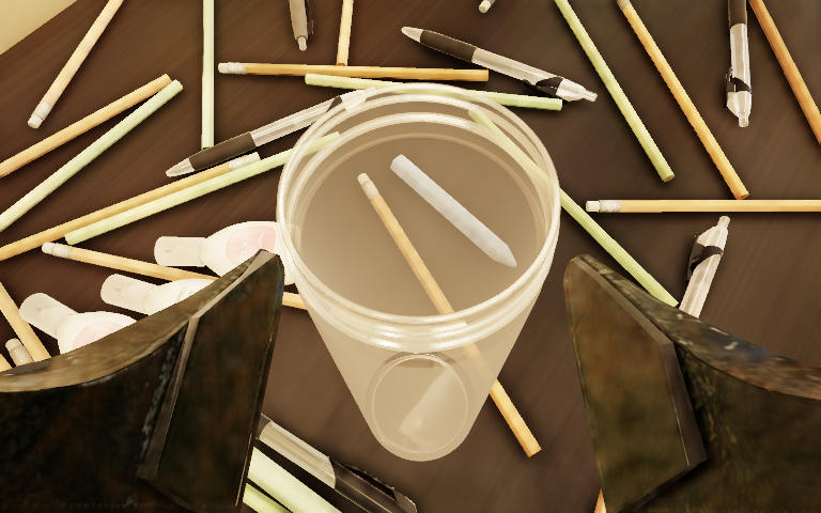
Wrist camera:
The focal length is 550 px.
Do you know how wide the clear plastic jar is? About 54 millimeters.
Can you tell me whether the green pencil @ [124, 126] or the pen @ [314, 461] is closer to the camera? The pen.
